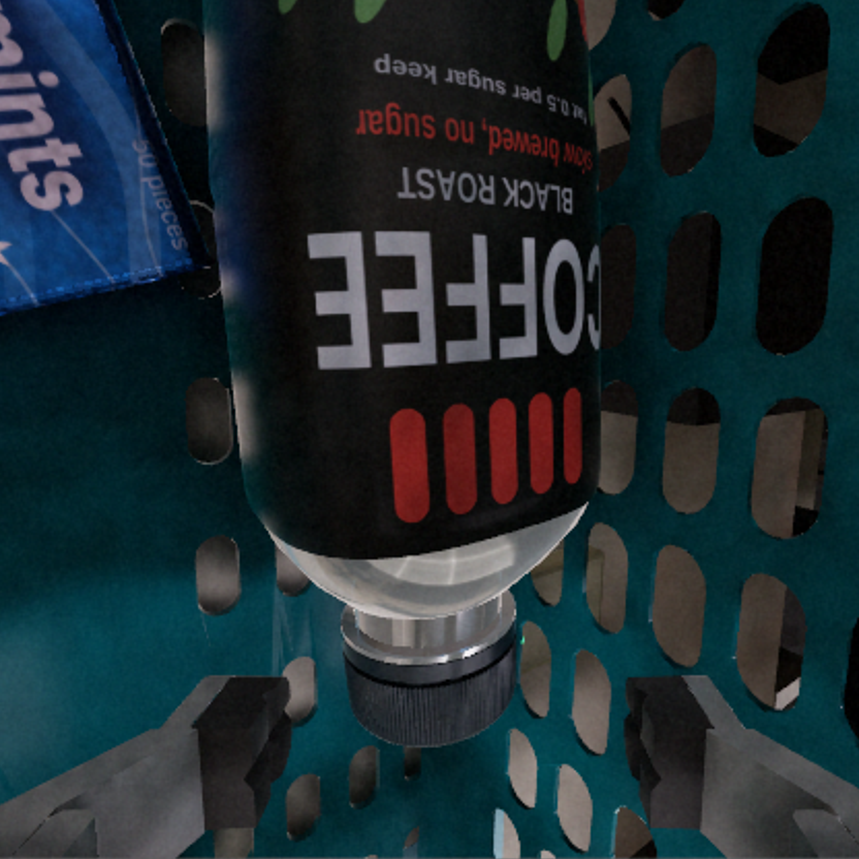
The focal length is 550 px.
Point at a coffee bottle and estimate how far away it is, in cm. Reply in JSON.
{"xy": [401, 139], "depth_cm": 7.4}
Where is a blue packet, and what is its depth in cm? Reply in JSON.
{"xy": [11, 44], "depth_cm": 8.5}
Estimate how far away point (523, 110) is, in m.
0.083
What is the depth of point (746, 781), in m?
0.081
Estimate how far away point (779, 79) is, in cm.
24.4
